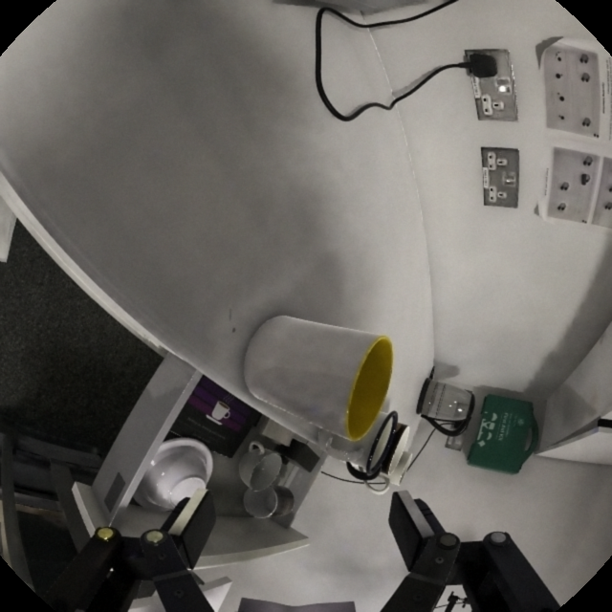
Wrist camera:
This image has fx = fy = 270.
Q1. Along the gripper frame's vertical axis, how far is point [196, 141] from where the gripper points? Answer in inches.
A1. up 8.1 inches

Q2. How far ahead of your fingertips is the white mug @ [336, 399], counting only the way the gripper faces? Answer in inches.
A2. about 1.7 inches

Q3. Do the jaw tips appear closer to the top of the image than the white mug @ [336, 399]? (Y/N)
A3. N

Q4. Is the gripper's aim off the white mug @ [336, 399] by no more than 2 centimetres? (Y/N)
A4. N

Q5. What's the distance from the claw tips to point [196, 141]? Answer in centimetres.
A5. about 21.9 centimetres

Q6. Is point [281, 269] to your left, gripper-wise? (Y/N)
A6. Y

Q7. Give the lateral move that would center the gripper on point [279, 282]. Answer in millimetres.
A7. left 21 millimetres

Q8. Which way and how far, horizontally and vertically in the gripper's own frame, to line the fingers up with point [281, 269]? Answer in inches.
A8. left 0.8 inches / up 5.3 inches

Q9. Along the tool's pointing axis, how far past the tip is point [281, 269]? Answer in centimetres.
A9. about 11.2 centimetres

